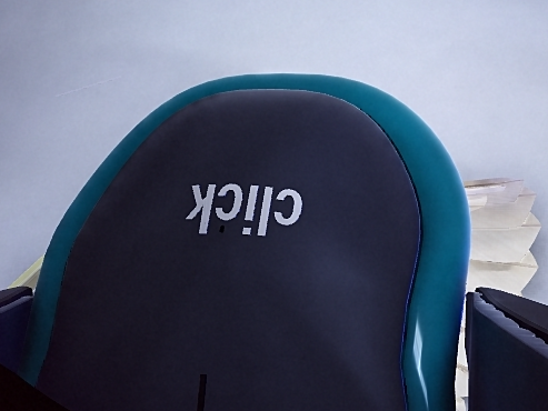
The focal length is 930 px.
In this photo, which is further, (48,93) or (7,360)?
(48,93)

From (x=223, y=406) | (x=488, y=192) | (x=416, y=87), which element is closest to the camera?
(x=223, y=406)

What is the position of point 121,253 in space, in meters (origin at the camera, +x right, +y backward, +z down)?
(-0.018, -0.110, 0.006)

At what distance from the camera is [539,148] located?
0.911 feet

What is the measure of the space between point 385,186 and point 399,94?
184 millimetres

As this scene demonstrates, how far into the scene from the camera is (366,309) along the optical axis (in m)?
0.104

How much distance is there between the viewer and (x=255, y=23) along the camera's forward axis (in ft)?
1.043

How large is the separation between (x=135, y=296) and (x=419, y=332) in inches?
1.29

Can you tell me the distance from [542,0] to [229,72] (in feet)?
0.351

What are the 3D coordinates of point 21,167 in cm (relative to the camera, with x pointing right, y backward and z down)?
(-8.2, -30.5, -1.2)

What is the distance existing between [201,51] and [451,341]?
224 mm

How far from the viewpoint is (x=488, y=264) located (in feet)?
0.827

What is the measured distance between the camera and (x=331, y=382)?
0.327 feet

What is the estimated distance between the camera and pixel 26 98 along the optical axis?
12.53 inches

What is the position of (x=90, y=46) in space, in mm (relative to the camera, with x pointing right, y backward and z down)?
(-63, -325, -55)

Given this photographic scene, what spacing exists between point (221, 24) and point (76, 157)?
0.067 meters

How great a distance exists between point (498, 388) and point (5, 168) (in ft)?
0.778

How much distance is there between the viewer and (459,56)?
0.978 feet

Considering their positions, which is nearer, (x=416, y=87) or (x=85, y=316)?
(x=85, y=316)

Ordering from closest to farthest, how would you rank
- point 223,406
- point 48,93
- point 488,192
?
point 223,406
point 488,192
point 48,93

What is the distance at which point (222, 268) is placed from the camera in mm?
105

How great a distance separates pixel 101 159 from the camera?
302mm

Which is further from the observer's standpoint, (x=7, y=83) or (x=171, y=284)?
(x=7, y=83)
